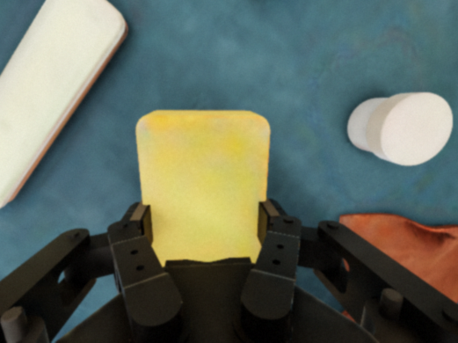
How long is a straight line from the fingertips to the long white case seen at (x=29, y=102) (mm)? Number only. 158
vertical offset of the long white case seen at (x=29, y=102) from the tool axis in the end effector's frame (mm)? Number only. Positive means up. 65
